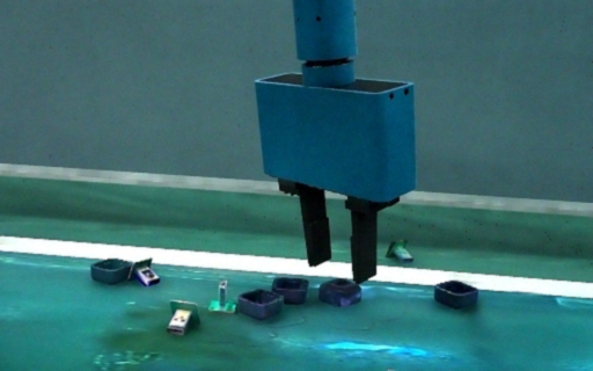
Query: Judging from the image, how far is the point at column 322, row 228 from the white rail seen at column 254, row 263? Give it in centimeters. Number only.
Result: 10.4
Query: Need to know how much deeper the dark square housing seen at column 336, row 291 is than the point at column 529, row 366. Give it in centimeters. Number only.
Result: 9.5
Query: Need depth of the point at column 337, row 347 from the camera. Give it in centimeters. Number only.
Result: 50.9
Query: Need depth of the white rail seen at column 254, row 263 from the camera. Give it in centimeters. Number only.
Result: 67.9
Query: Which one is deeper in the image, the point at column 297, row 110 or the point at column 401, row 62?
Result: point at column 401, row 62
